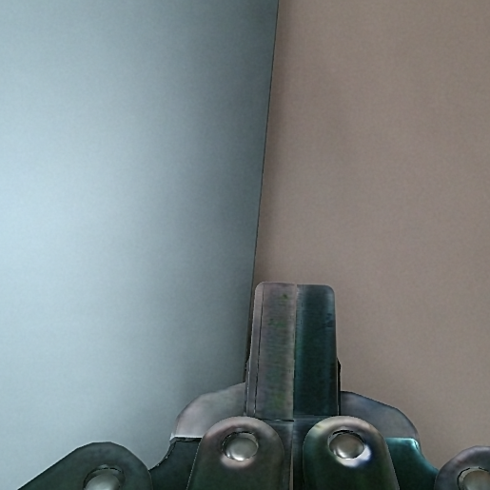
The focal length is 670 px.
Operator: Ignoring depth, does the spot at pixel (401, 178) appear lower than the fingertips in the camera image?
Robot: no
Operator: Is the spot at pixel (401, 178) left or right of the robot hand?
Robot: right
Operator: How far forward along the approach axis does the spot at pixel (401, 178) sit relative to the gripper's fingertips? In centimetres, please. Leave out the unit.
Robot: 7.2
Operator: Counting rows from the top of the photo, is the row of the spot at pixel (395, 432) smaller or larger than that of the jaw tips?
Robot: larger
